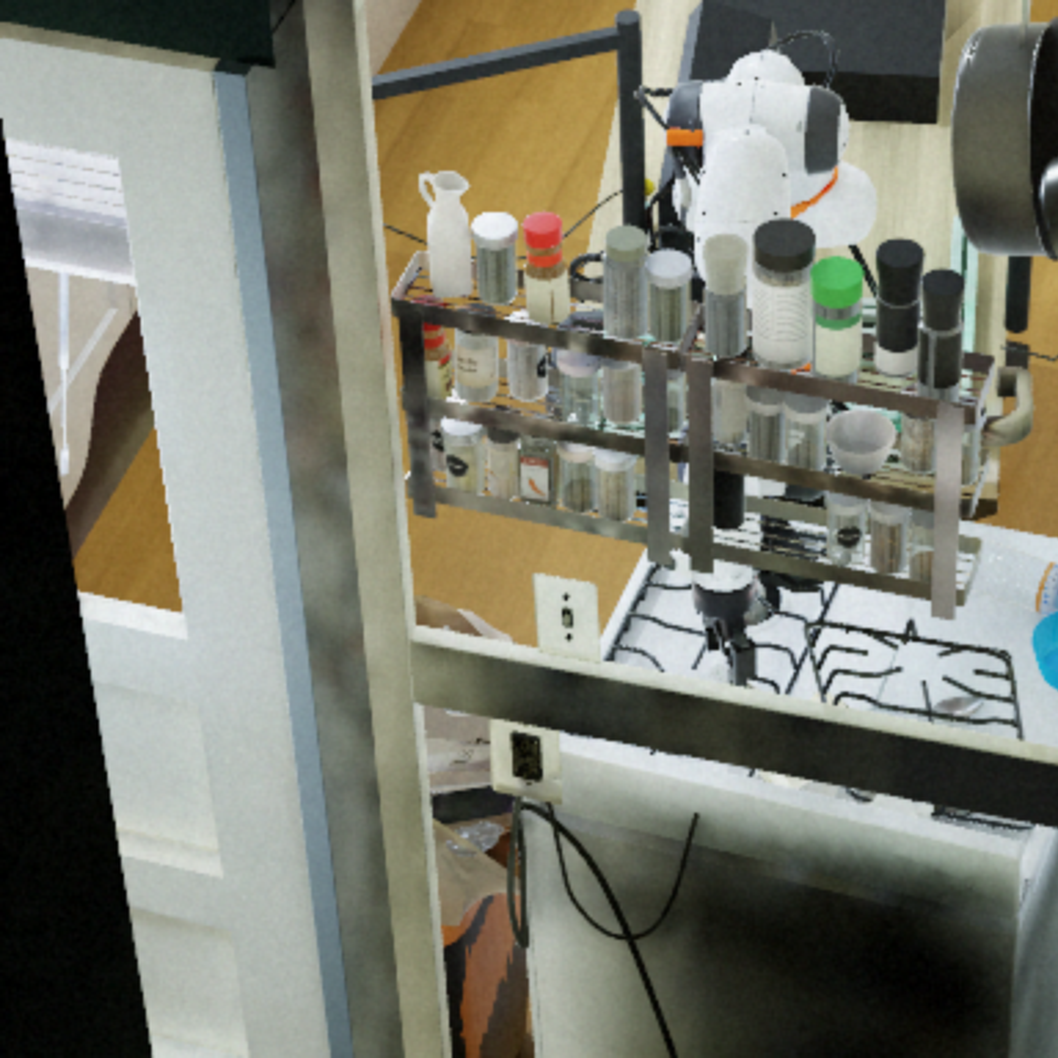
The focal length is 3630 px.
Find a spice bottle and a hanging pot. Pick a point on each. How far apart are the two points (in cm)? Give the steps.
Spice bottle: at (621, 309), depth ≈ 369.1 cm
Hanging pot: at (1001, 158), depth ≈ 358.5 cm
Gap in the image plane ≈ 40.4 cm
Depth gap = 369.1 - 358.5 = 10.6 cm
Straight-line distance = √(gap in the image plane² + depth gap²) = √(40.4² + 10.6²) = 41.8 cm
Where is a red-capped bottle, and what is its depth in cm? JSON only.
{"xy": [538, 238], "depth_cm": 366.9}
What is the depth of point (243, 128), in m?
3.432
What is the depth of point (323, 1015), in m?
4.324
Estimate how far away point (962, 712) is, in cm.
432.4
